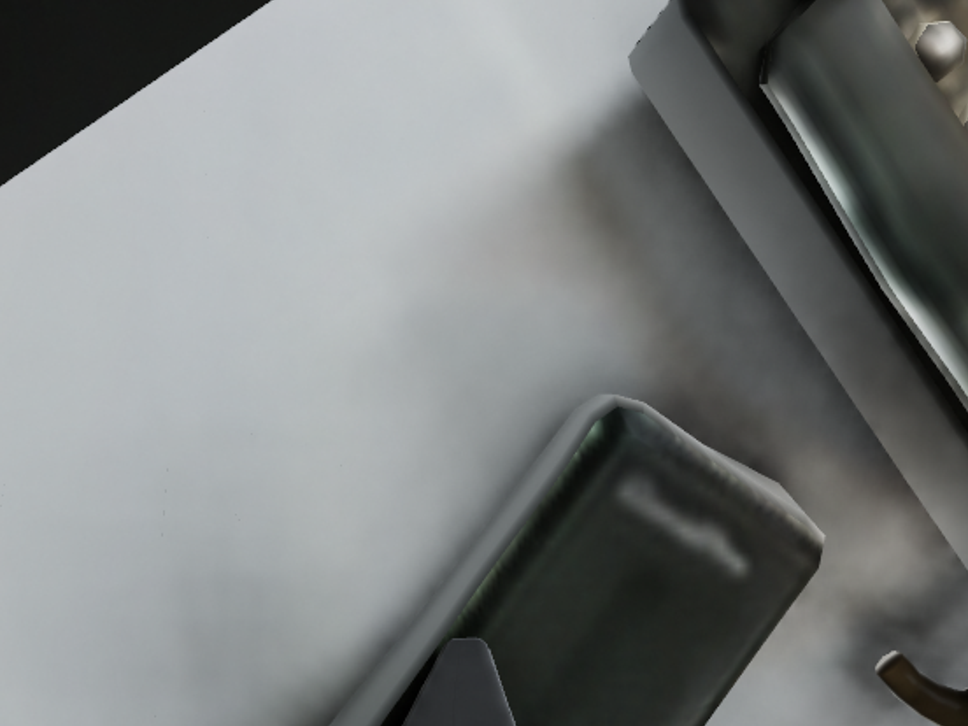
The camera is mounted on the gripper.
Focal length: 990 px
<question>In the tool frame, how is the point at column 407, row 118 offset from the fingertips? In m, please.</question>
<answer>Left: 0.009 meters; up: 0.056 meters; forward: 0.048 meters</answer>
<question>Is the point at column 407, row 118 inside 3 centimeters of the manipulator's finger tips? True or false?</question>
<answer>False</answer>
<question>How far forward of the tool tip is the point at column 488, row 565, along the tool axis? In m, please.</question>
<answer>0.009 meters</answer>
